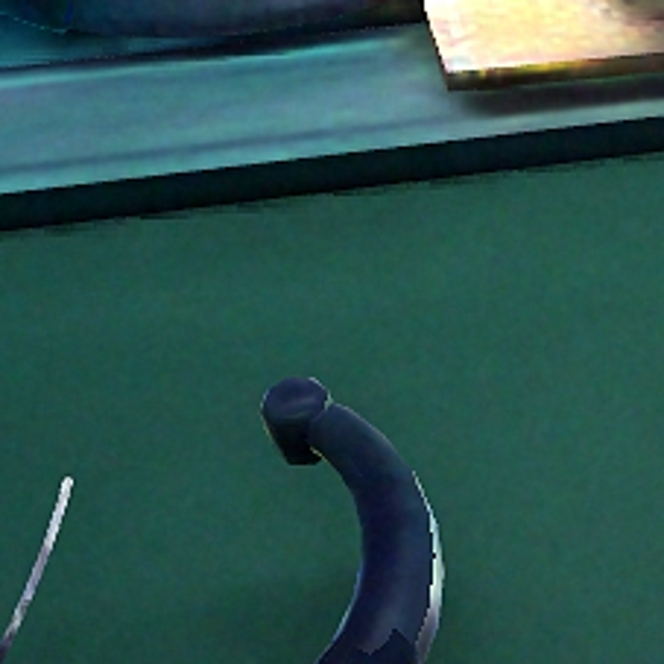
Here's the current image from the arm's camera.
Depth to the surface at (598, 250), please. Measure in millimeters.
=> Depth: 233 mm.
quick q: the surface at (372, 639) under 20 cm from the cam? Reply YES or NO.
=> YES.
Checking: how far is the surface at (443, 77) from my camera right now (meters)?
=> I'd say 0.26 m.
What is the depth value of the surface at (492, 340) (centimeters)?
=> Estimated at 22 cm.
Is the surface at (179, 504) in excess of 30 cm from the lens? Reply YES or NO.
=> NO.
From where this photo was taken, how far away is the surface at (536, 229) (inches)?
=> It's roughly 9 in from the lens.
